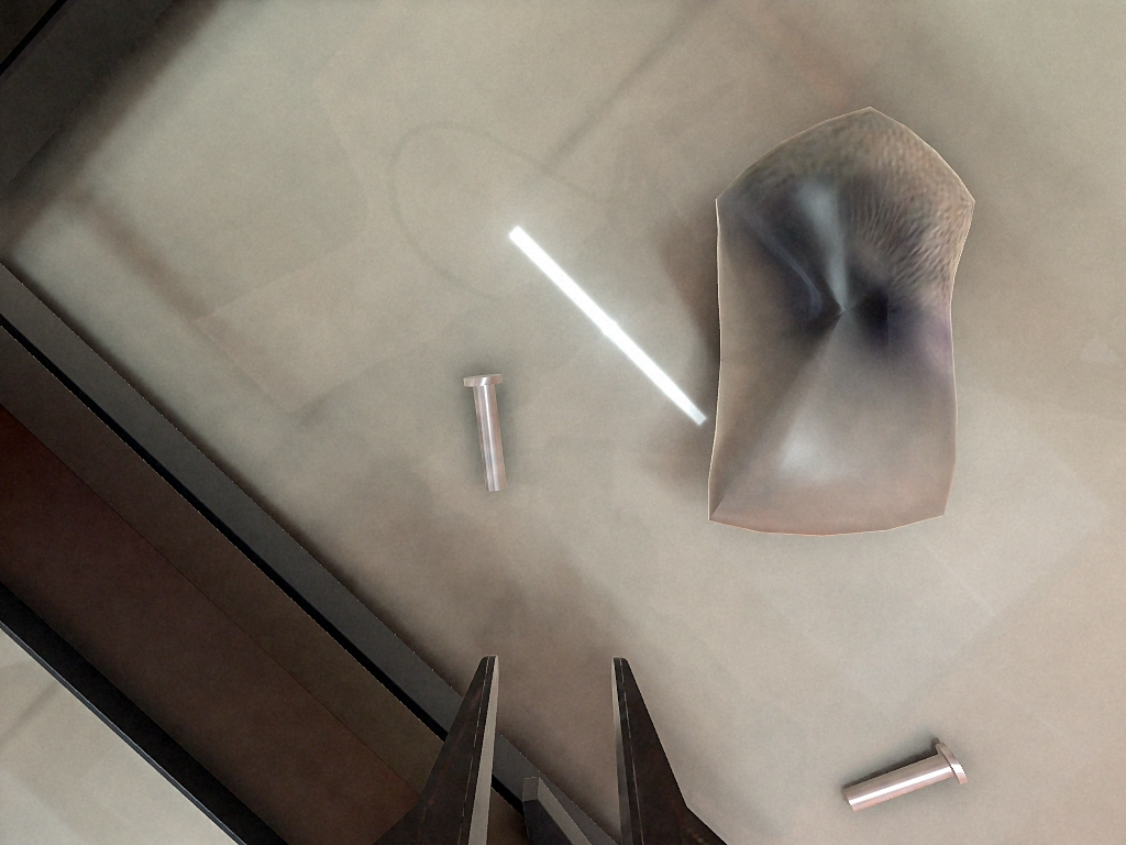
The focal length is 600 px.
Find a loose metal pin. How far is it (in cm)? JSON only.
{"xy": [938, 763], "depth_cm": 16.0}
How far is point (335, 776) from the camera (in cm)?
11.9
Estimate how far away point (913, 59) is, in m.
0.15
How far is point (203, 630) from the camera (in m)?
0.12
